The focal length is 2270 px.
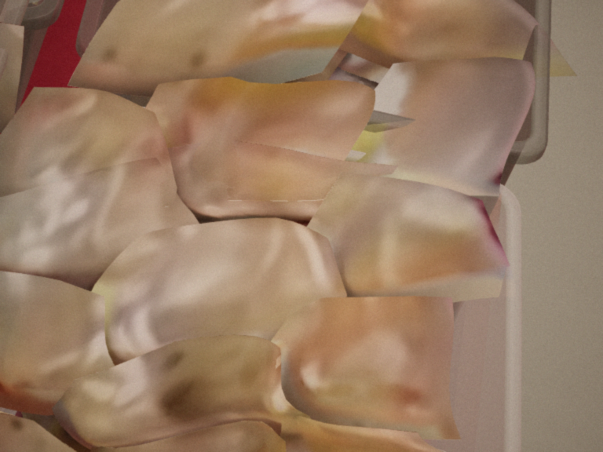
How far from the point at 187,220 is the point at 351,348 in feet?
0.420

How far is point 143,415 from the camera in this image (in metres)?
1.148

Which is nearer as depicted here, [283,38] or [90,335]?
[90,335]

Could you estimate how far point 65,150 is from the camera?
126.4 cm

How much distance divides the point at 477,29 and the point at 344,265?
10.37 inches

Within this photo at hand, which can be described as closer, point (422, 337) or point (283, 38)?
point (422, 337)

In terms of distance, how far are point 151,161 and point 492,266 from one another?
0.207 meters

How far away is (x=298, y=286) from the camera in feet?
4.136

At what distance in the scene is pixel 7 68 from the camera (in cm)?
124.6

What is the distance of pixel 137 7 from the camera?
1.354 m

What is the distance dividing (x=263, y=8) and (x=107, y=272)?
25.5cm

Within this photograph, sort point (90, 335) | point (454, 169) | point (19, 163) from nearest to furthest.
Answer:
point (90, 335) → point (19, 163) → point (454, 169)

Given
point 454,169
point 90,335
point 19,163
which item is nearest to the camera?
point 90,335

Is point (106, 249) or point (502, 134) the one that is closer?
point (106, 249)

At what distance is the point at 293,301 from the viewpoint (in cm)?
125.4

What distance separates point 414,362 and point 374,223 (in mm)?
104

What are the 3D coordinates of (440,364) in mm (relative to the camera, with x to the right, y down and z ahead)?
(75, 75, 1220)

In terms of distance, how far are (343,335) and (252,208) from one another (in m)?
0.116

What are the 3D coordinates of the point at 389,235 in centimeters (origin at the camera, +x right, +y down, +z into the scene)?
(5.0, 0.5, 128.5)

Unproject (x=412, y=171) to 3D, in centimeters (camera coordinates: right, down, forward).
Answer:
(6.5, -3.2, 133.1)

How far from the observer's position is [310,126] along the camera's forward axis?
1338mm

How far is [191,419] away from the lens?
3.860ft

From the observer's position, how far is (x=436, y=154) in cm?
135.4
